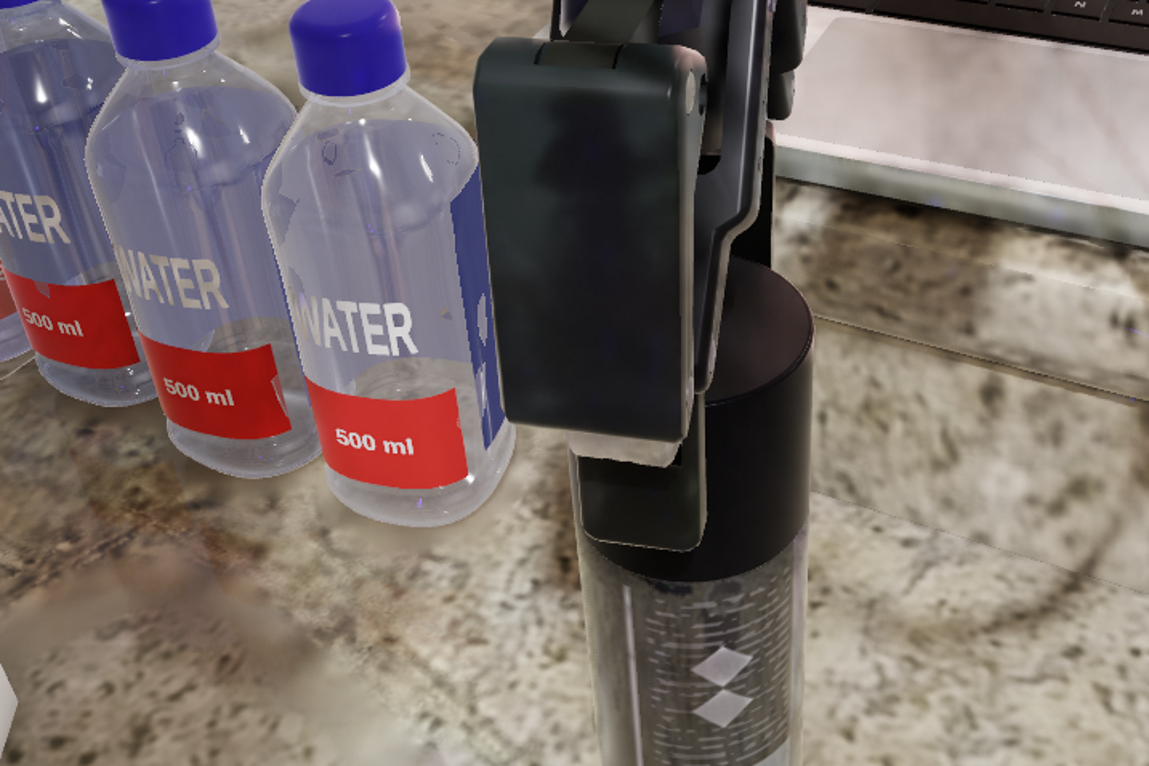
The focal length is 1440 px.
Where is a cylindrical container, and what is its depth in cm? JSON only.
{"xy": [677, 677], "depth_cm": 31.0}
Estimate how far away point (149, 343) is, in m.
0.479
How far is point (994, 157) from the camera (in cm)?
41.0
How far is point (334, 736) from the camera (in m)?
0.420
